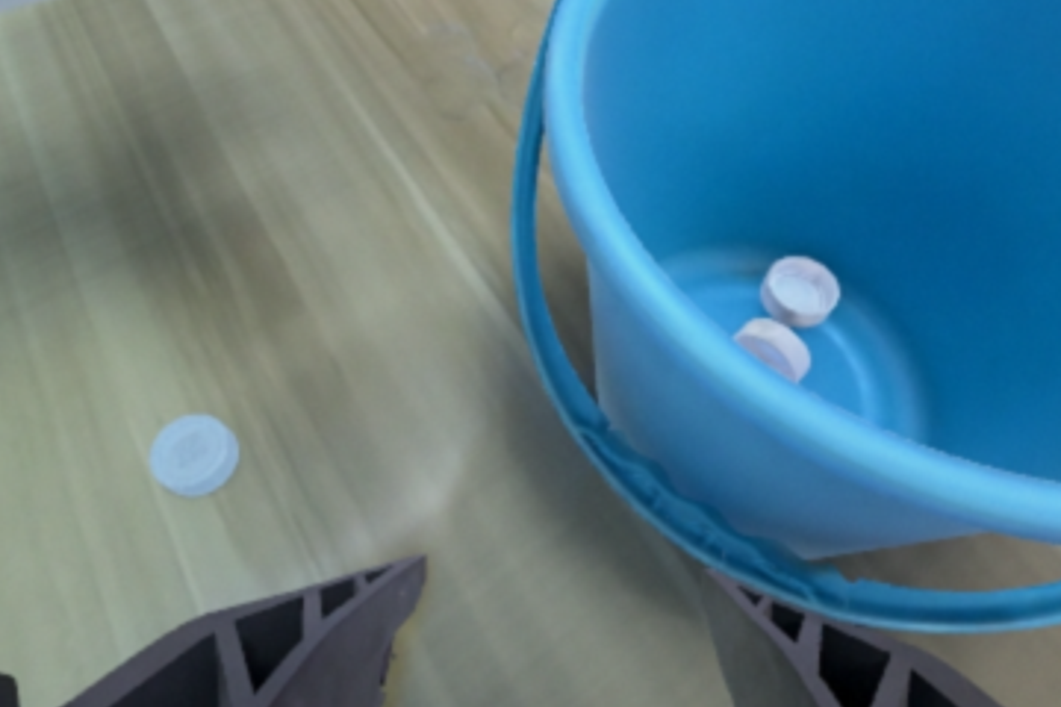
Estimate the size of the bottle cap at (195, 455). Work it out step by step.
True size ≈ 3.4 cm
Edge pixels: (150, 455), (237, 455)
Size in pixels = 237 − 150 = 87 px
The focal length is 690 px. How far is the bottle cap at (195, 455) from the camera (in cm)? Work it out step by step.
Distance = focal length × true size / size in pixels = 690 × 3.4 / 87 = 27.0 cm
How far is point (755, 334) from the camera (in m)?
0.295
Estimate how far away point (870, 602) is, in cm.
19.4
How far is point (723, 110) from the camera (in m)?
0.275
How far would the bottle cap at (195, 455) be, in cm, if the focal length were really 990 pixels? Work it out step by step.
Distance = focal length × true size / size in pixels = 990 × 3.4 / 87 = 38.7 cm
